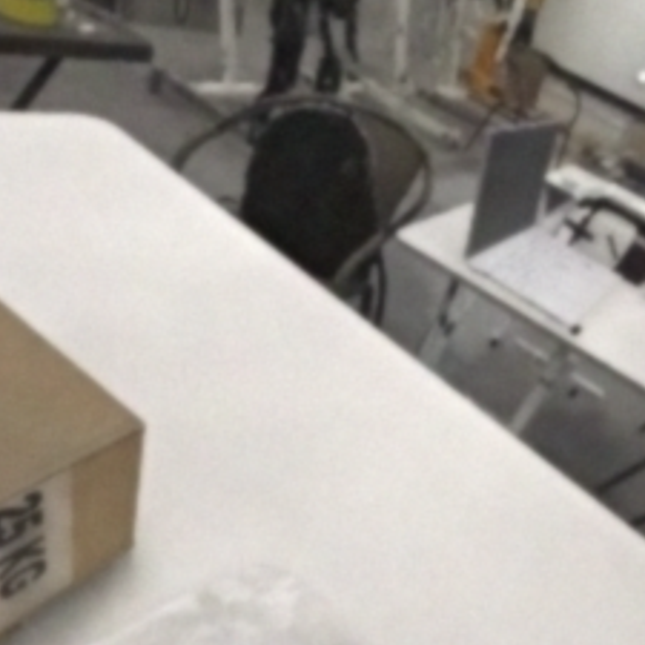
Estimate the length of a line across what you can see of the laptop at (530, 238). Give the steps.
Physical span ≈ 35.9 cm
Edge pixels: (489, 131), (565, 326)
Apparent span = √((565 − 489)² + (326 − 131)²) = 209 px
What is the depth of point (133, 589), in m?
0.345
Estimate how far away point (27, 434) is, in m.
0.265
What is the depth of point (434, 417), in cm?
56.5
